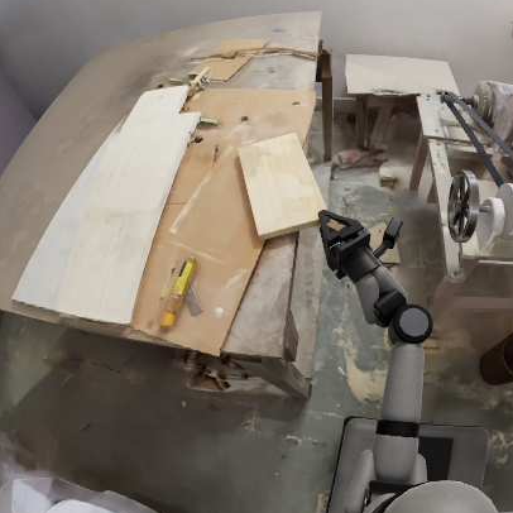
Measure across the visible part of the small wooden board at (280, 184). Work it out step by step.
True span ≈ 13.6 cm
Edge pixels: (247, 194), (314, 176)
Span in the image = sqrt((314 - 247)^2 + (194 - 176)^2) = 69 px
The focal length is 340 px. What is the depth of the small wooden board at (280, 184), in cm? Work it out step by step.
Distance = focal length * true span / span in the image = 340 * 13.6 / 69 = 67.0 cm
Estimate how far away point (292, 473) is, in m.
1.004
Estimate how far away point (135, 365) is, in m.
1.250
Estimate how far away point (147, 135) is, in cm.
81.2
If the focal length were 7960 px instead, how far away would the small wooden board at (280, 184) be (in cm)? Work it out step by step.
Distance = focal length * true span / span in the image = 7960 * 13.6 / 69 = 1568.9 cm
